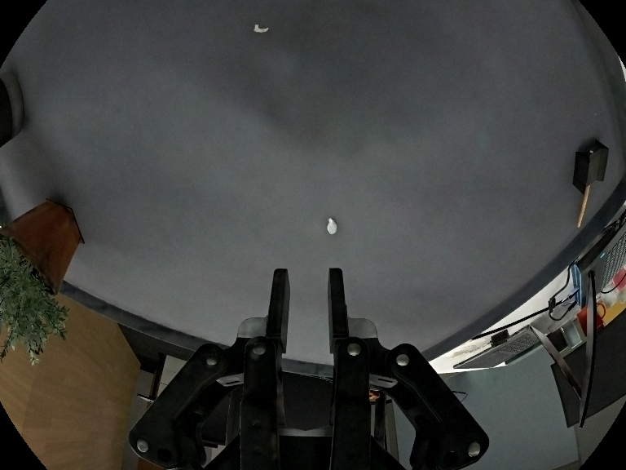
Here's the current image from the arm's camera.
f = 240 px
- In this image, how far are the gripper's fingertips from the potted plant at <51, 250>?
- The fingertips are 25.3 cm from the potted plant.
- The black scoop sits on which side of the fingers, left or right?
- Easy: right.
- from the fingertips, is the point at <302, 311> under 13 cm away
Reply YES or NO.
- NO
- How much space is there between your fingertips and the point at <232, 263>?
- 12.1 cm away.
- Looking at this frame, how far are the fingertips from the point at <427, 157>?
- Looks like 11.4 cm.
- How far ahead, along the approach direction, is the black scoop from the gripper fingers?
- Something like 5.8 cm.
